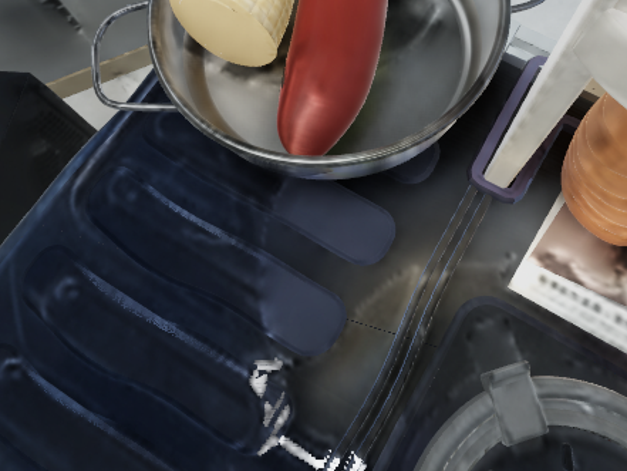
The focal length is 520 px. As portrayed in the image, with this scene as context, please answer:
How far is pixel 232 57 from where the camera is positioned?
0.16 metres

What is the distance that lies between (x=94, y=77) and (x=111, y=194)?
0.114 ft

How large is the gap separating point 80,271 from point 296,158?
2.88 inches

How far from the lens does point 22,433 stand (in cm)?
14.5

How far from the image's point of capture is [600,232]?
0.14 m

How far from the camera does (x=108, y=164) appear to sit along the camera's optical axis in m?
0.16

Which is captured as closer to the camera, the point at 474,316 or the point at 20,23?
the point at 474,316

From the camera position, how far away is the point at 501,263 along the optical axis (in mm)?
145

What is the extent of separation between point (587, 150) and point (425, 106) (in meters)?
0.05

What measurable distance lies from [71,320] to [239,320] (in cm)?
4.6

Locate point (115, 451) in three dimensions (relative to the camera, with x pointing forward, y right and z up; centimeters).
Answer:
(14.1, -4.9, -5.4)

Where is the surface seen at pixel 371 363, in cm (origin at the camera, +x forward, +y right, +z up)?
(14.1, 1.6, -3.4)

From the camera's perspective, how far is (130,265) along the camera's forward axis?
0.15m

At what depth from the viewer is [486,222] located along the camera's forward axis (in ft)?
0.48

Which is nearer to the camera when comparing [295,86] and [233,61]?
[295,86]

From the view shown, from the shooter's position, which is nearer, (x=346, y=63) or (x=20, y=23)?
(x=346, y=63)

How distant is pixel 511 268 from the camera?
144 mm

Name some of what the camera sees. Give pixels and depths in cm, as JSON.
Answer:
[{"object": "red chili pepper", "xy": [314, 121], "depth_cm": 13.6}]
